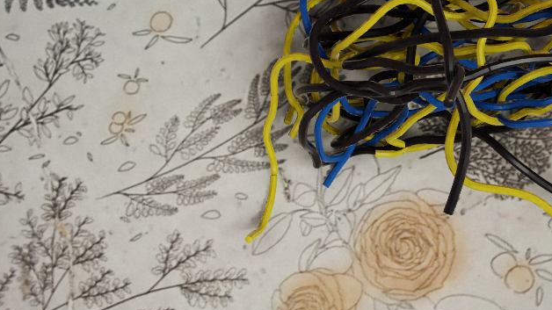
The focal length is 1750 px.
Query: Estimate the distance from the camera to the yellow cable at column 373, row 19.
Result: 0.602 m
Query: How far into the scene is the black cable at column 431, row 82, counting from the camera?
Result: 0.591 m
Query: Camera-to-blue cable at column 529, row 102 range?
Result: 0.633 m
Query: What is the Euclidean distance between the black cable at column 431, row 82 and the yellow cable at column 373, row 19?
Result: 0.031 m
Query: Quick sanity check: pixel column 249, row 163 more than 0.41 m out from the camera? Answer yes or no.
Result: Yes
